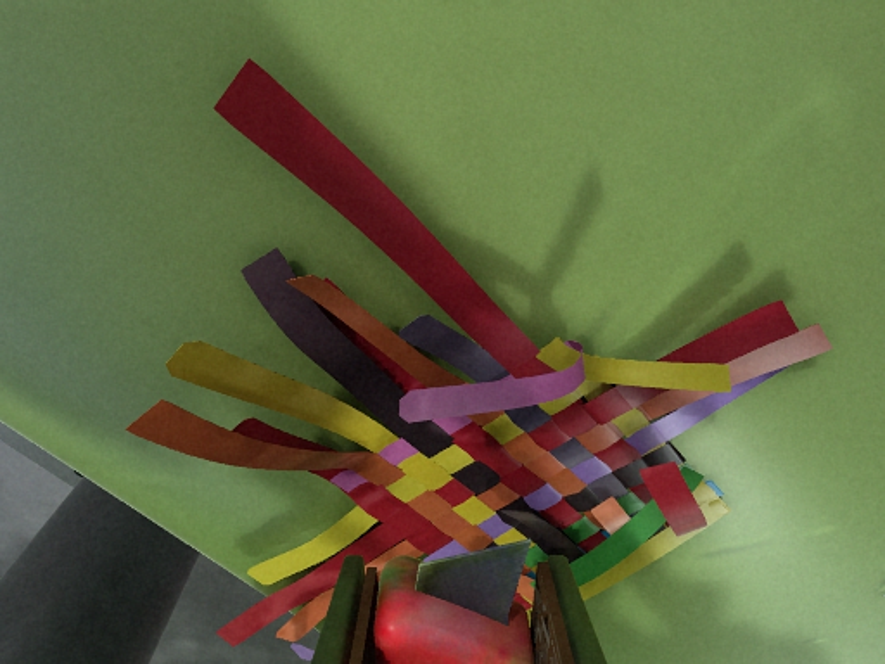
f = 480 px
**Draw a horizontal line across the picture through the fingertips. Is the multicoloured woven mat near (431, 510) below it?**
No.

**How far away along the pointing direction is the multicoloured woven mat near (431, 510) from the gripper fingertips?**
10.3cm.

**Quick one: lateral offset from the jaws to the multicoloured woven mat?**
Left 0.8cm.

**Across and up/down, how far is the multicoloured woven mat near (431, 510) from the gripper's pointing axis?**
Left 0.8cm, down 6.2cm.

